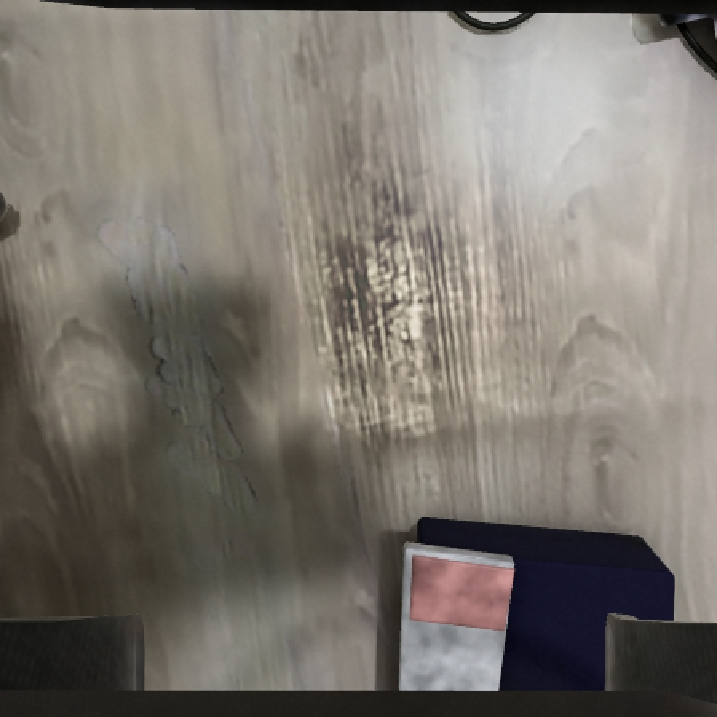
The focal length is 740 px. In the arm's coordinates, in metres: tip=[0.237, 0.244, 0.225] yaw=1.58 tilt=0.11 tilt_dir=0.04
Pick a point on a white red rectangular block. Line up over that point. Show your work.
White red rectangular block: at (465, 588)
Spot straight below the gripper: (385, 350)
Offset right in the picture: about 0.036 m
Offset up in the picture: about -0.100 m
Picture right, in the arm's axes = (cos(yaw), sin(yaw)) = (cos(1.58), sin(1.58)) = (-0.009, 1.000)
Picture up, in the arm's axes = (-sin(yaw), cos(yaw)) = (-1.000, -0.009)
Move = offset right * picture right + offset up * picture up = 0.036 * (-0.009, 1.000) + (-0.100) * (-1.000, -0.009) = (0.100, 0.037) m
Goal = tip + move = (0.237, 0.244) + (0.100, 0.037) = (0.337, 0.281) m
Distance to move = sqrt(0.100^2 + 0.037^2) = 0.107 m
Already lined up (within 0.02 m)? 0.107 >= 0.02, so no
